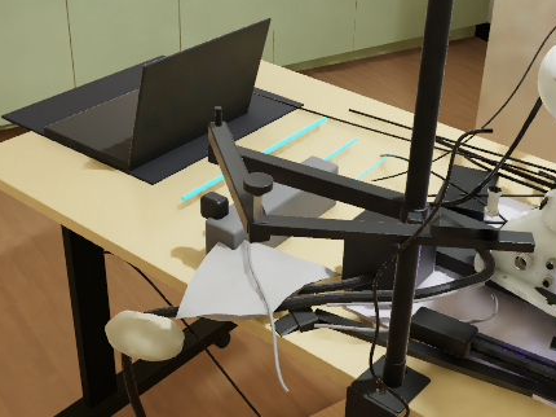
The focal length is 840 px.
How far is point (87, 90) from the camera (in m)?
1.851
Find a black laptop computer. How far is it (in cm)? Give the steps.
Pixel: (226, 69)
Opposite edges: (76, 148), (262, 55)
Size in the image = √((262 - 76)² + (148 - 55)²) = 208 px
Actual size ≈ 40.6 cm
Distance from the camera = focal length × actual size / size in the image = 840 × 40.6 / 208 = 164.0 cm
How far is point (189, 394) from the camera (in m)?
2.176
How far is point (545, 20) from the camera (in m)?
2.421
